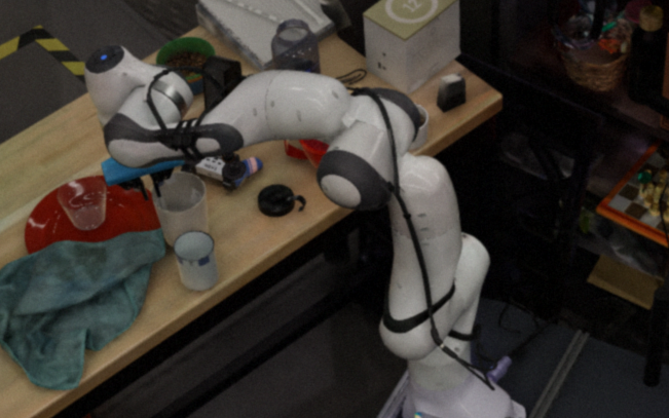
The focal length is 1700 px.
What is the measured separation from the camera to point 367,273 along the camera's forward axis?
12.883 feet

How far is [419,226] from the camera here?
2651mm

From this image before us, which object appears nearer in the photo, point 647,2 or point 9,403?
point 9,403

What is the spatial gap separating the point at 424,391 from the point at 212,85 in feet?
2.413

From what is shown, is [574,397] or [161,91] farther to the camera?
[574,397]

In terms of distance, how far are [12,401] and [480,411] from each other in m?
0.811

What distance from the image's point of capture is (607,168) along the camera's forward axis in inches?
153.96

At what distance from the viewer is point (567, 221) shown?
3.721m

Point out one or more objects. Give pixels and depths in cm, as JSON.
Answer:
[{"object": "small clear cup", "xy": [81, 217], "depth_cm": 312.4}, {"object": "small tapered block", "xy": [447, 87], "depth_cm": 329.0}, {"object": "teal towel", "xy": [87, 296], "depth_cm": 303.7}]

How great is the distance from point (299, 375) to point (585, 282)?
28.91 inches

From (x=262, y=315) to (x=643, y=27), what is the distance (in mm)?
1295

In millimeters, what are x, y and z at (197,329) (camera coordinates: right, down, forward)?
(-251, 221, 3133)

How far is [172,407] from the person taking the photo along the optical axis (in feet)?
12.163

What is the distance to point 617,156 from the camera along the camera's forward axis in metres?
3.935

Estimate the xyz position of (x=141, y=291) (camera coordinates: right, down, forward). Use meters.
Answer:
(-0.346, 0.147, 3.056)

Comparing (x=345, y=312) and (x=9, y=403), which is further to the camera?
(x=345, y=312)

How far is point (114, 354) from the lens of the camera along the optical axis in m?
2.989

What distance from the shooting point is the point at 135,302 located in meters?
3.042
